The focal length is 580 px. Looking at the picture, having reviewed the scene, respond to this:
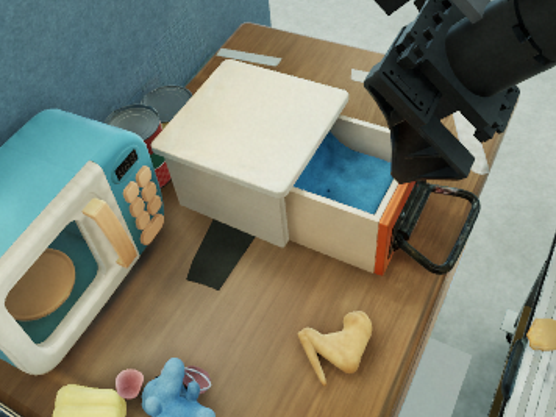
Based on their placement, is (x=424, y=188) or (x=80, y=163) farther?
(x=424, y=188)

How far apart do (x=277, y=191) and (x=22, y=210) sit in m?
0.21

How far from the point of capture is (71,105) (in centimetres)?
59.4

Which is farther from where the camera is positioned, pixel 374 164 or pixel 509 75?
pixel 374 164

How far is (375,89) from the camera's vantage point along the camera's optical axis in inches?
15.76

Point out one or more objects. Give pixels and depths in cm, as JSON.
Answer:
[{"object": "white drawer cabinet", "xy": [252, 169], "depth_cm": 53.7}, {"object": "blue plush toy", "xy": [158, 400], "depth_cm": 47.2}, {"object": "toy chicken wing", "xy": [341, 353], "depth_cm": 50.8}]

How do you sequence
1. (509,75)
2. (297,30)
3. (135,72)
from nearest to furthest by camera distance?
(509,75)
(135,72)
(297,30)

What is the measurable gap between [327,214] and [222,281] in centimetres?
12.9

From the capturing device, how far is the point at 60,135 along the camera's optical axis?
0.52m

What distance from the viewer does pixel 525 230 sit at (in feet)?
4.52

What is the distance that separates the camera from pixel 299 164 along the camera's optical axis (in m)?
0.54

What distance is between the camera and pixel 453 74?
1.306 ft

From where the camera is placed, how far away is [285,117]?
57.5cm

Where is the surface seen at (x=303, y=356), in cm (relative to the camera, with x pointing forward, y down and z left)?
(53.0, 13.3, -2.2)

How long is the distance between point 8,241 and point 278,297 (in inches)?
9.95

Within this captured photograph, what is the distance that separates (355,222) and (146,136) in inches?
9.51

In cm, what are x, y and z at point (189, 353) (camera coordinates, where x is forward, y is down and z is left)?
(53.9, 13.4, 8.2)

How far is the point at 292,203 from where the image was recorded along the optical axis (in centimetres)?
55.3
